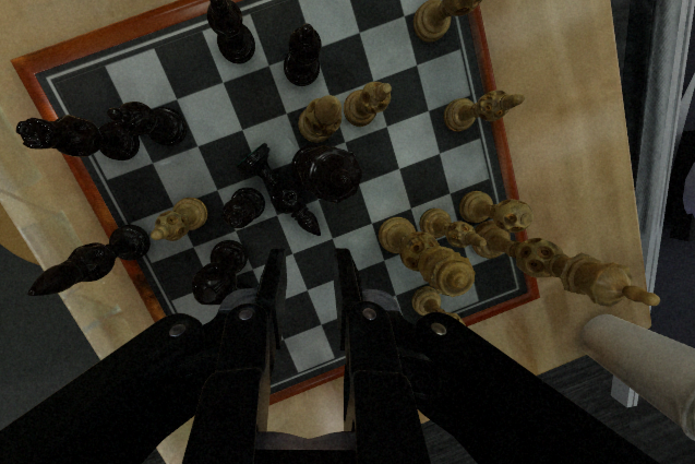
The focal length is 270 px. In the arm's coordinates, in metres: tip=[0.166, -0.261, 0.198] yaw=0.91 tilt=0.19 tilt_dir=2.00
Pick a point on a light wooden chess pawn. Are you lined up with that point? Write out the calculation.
Light wooden chess pawn: pixel (175, 223)
Going straight down, the gripper lands at: (299, 218)
Offset right in the picture ≈ -0.088 m
Offset up in the picture ≈ 0.005 m
Picture right, in the arm's axes = (cos(yaw), sin(yaw)) = (cos(0.91), sin(0.91)) = (0.614, 0.790)
Picture up, in the arm's axes = (-sin(yaw), cos(yaw)) = (-0.790, 0.614)
Move = offset right × picture right + offset up × picture up = -0.088 × (0.614, 0.790) + 0.005 × (-0.790, 0.614) = (-0.058, -0.066) m
Goal = tip + move = (0.166, -0.261) + (-0.058, -0.066) = (0.108, -0.327) m
Distance to move = √((-0.058)² + (-0.066)²) = 0.088 m
Lined up (within 0.02 m)? 0.088 ≥ 0.02, so no
